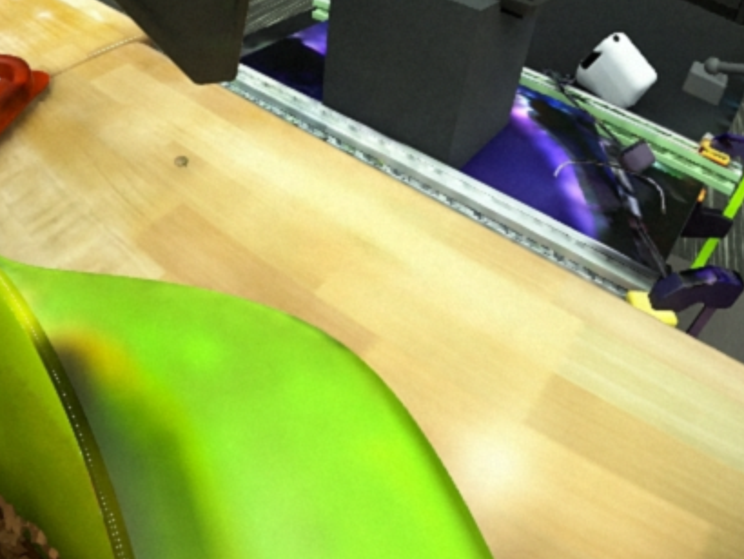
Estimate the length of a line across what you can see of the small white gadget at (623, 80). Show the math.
Physical size ≈ 8.4 cm
Edge pixels: (593, 50), (640, 97)
Size in the image = √((640 - 593)² + (97 - 50)²) = 66 px
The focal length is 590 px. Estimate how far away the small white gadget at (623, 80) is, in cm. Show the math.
Depth = focal length · physical size / size in the image = 590 · 8.4 / 66 = 75.1 cm
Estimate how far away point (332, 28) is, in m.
0.490
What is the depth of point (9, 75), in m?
0.242
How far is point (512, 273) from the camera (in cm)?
21.5
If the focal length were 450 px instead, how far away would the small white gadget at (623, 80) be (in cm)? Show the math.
Depth = focal length · physical size / size in the image = 450 · 8.4 / 66 = 57.3 cm
